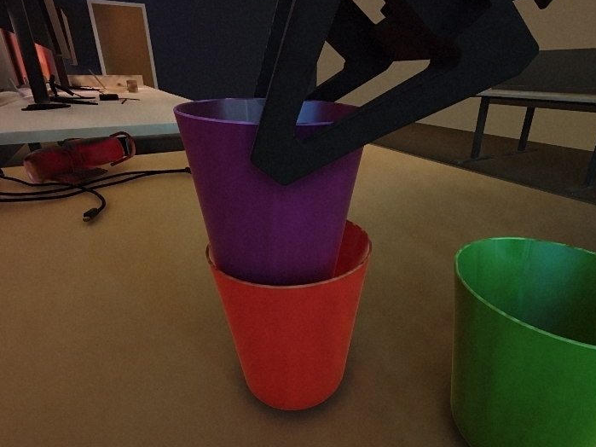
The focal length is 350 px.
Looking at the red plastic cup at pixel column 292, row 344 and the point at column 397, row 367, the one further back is the point at column 397, row 367.
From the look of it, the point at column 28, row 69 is 62 in from the camera.
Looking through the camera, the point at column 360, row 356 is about 8 in away.
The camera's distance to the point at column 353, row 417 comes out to 7 in.
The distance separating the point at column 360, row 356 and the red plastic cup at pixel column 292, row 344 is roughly 3 in.
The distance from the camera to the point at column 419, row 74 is 4 in.
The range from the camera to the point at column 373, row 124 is 4 in.
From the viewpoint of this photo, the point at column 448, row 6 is 3 in away.
